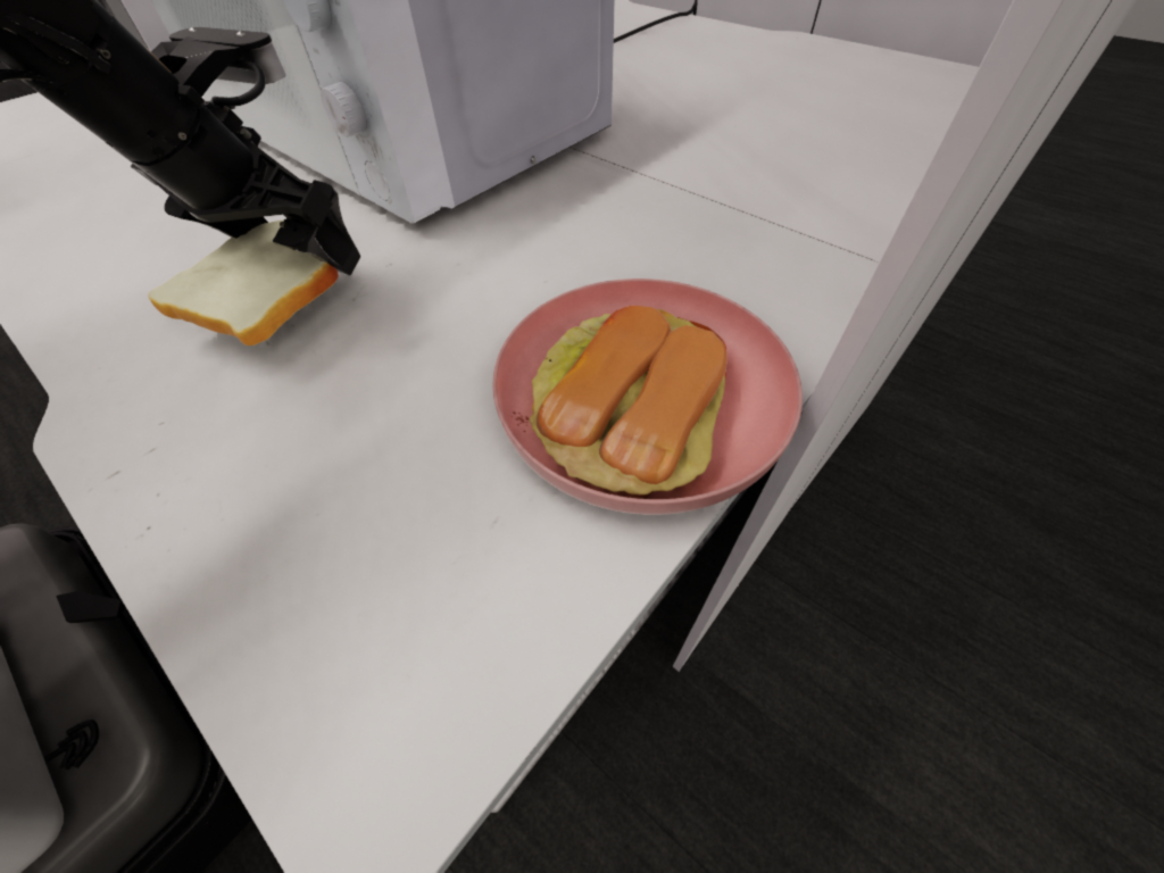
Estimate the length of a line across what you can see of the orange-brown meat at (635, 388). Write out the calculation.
True size ≈ 9.5 cm
Edges: (578, 358), (697, 421)
Size in the image = sqrt((697 - 578)^2 + (421 - 358)^2) = 135 px
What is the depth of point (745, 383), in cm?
37.7
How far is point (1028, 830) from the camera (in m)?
0.799
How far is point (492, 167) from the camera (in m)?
0.535
